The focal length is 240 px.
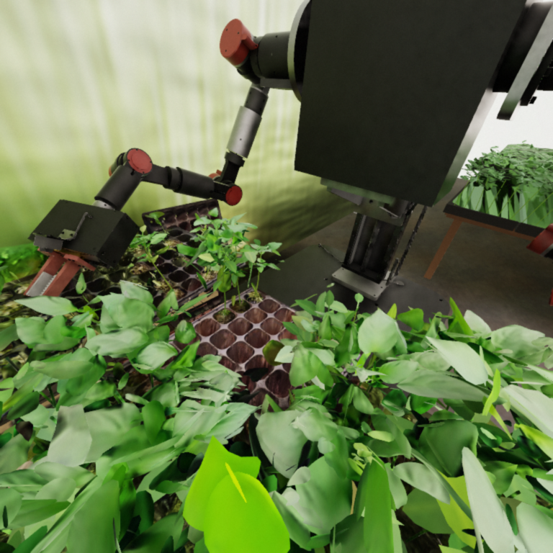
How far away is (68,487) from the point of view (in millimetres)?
139

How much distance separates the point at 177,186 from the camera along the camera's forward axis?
590mm

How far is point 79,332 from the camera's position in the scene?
23.3cm

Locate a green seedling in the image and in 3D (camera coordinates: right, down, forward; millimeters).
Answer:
[211, 242], at (-105, -55, 394)

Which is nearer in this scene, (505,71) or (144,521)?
(144,521)

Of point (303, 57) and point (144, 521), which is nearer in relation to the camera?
point (144, 521)

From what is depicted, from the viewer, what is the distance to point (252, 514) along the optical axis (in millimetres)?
91

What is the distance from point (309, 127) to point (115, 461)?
556 millimetres

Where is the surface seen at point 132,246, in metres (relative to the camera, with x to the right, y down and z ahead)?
(-0.294, -0.061, 0.498)

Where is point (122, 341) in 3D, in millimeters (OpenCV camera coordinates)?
(-139, 59, 221)

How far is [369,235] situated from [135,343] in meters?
0.734

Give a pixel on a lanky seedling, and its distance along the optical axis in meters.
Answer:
[158, 238], 0.499 meters

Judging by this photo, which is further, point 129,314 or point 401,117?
point 401,117

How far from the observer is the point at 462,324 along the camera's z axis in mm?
253

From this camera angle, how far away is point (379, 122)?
0.406 meters

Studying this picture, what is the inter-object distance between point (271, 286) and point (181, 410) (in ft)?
2.056

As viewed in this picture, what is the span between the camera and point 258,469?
0.096m

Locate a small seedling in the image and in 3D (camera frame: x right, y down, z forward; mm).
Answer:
(255, 299), at (-44, 51, 528)

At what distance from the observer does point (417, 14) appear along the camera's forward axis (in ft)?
1.074

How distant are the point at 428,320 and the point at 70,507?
0.825 m
